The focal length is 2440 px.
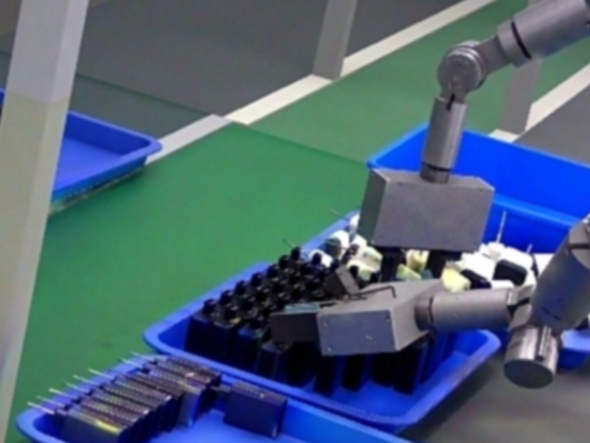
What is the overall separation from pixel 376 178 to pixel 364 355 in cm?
32.0

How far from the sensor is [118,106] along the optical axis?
11.796 ft

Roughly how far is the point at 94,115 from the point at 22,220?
1.503 meters

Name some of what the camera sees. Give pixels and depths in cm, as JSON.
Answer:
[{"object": "white block", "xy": [517, 266], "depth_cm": 305.7}]

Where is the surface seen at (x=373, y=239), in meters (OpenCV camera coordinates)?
(0.093, 0.022, 2.900)

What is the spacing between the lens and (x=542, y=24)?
286.5 centimetres

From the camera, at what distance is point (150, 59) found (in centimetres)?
391.1

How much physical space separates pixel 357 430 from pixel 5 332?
526 mm

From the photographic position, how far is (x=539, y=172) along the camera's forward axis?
3539mm

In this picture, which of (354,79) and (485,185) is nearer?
(485,185)

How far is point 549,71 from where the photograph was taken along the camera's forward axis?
14.780 feet

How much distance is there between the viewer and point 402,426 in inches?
98.71

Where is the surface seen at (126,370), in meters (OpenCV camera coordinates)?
(-0.171, 0.151, 2.485)

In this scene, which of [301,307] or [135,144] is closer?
[301,307]

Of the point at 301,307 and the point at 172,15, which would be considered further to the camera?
the point at 172,15

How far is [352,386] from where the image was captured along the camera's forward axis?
8.730 ft

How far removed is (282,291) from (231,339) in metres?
0.147

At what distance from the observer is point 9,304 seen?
2048 mm
